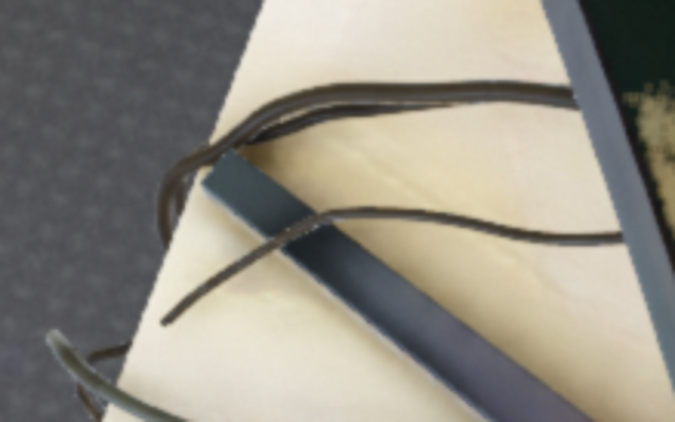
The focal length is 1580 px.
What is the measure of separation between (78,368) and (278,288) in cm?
5.9

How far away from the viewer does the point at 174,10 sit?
4.185 ft

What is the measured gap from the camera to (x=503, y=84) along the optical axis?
374 millimetres

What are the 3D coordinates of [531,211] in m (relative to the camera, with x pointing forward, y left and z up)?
(0.446, -0.054, 0.000)

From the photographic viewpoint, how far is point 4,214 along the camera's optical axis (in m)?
1.236

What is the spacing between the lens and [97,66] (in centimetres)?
126.5

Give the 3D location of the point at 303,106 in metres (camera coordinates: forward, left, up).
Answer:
(0.422, 0.009, 0.028)

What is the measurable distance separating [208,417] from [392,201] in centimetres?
7.9

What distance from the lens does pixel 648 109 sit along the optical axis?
28.4cm

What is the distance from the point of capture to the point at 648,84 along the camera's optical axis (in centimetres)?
28.1

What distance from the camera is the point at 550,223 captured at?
0.445 meters

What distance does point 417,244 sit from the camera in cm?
44.4

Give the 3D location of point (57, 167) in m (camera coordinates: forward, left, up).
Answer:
(1.244, 0.221, 0.034)

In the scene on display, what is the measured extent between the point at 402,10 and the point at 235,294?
97mm

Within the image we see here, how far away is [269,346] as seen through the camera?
1.437ft

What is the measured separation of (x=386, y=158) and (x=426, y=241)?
27 mm
